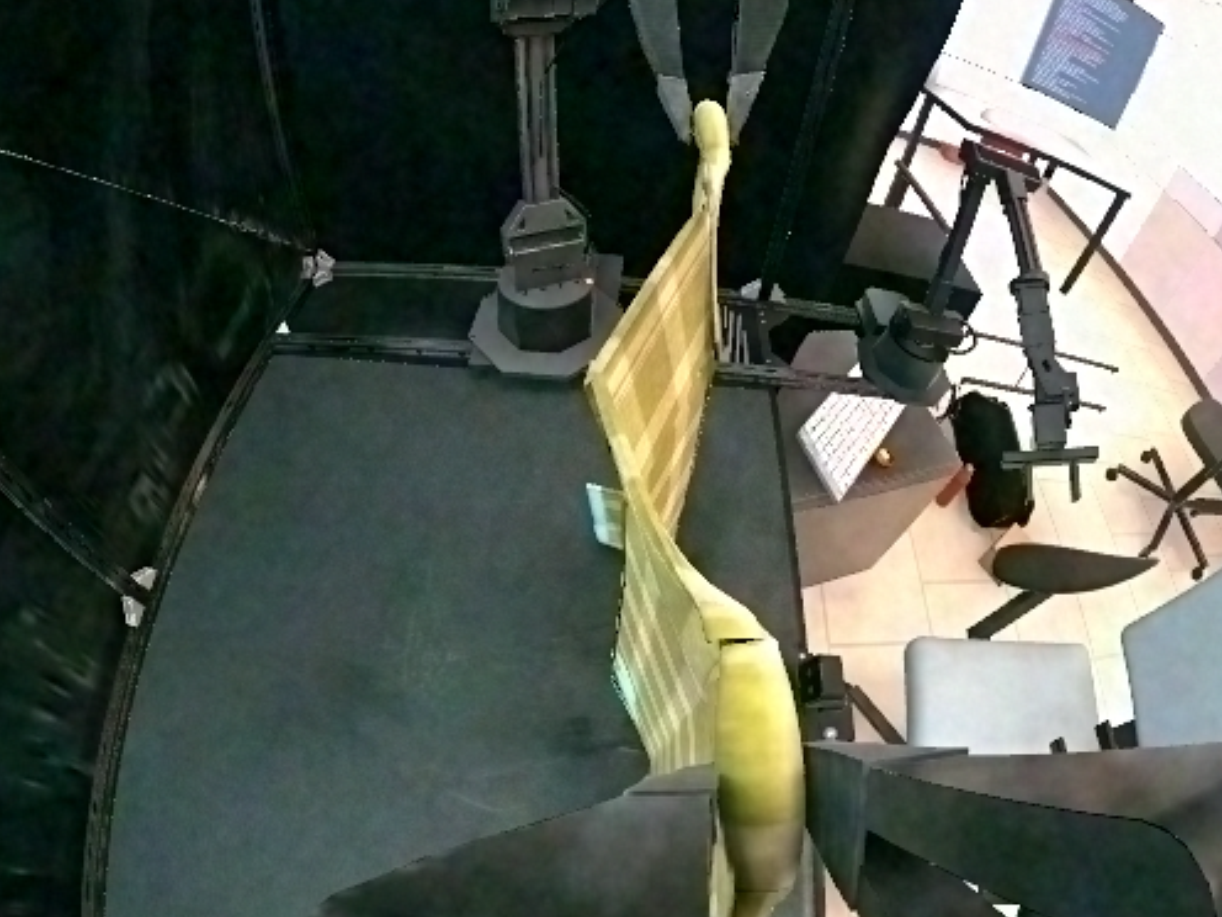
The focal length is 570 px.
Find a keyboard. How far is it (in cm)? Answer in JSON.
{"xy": [836, 442], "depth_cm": 104.8}
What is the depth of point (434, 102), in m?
0.62
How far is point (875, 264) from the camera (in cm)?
183.8
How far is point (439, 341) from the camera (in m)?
0.72
